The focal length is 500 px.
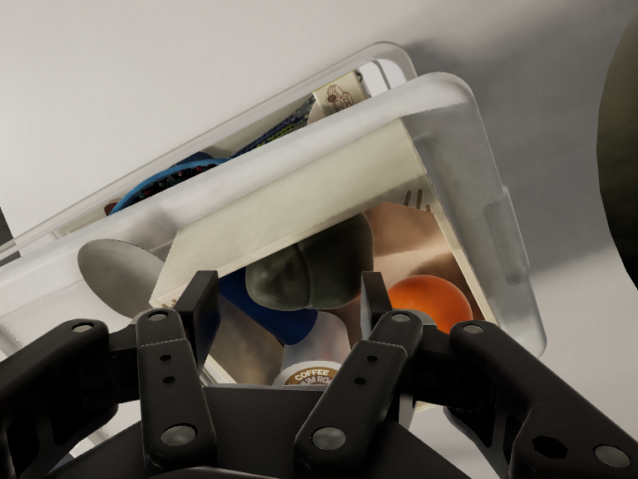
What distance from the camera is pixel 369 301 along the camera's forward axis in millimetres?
154

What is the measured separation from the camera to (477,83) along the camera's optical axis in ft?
1.18

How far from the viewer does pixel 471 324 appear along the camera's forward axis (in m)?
0.13

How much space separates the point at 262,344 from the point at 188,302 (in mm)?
150

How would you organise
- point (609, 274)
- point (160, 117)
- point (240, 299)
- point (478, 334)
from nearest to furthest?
point (478, 334)
point (240, 299)
point (160, 117)
point (609, 274)

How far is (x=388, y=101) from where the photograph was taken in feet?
0.78

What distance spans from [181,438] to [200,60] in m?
0.32

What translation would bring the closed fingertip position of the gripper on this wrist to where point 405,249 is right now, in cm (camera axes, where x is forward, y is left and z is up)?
(9.3, -5.9, 1.4)

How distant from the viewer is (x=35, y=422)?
0.11 m

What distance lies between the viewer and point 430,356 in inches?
5.13

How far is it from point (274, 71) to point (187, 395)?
298 mm

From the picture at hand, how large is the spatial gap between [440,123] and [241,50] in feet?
0.56

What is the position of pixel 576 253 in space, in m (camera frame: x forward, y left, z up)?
(0.429, -0.220, -0.012)

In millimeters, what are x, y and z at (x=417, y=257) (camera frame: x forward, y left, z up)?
(283, -56, -10)

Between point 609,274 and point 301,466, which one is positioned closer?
point 301,466

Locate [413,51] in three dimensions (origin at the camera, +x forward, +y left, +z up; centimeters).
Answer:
(34.8, -6.6, 13.0)

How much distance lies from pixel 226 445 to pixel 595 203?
402 mm

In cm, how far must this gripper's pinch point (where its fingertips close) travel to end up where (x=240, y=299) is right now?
8.0

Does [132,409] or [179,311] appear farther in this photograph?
[132,409]

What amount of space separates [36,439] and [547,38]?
1.210ft

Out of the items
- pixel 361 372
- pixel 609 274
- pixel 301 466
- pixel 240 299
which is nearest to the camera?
pixel 301 466

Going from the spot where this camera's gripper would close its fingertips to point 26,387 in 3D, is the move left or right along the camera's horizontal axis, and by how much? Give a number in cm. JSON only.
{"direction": "left", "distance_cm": 5.3}

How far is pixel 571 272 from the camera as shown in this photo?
43.9 centimetres

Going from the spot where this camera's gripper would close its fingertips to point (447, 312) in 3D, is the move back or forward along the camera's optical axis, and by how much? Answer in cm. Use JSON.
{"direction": "forward", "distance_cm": 6.4}

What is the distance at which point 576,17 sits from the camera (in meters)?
0.34

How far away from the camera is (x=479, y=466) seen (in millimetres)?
565

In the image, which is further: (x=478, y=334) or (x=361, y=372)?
(x=478, y=334)
